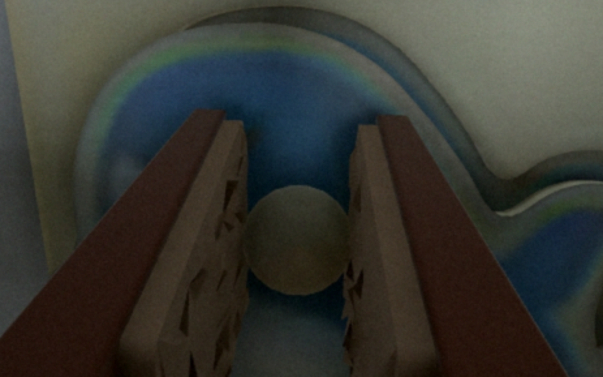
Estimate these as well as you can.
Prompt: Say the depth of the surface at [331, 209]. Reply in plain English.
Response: Its depth is about 65 millimeters.

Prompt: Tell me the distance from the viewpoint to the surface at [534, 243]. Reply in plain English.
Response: Approximately 75 millimeters.

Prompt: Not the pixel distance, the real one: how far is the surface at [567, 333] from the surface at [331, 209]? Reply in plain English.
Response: Somewhere around 36 millimeters.

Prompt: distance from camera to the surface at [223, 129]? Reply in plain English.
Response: Maybe 63 millimeters.

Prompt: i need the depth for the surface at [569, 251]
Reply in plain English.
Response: 75 millimeters.

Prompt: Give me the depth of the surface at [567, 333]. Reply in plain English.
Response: Roughly 76 millimeters.

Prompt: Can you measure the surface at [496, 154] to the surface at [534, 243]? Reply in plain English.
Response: Somewhere around 13 millimeters.

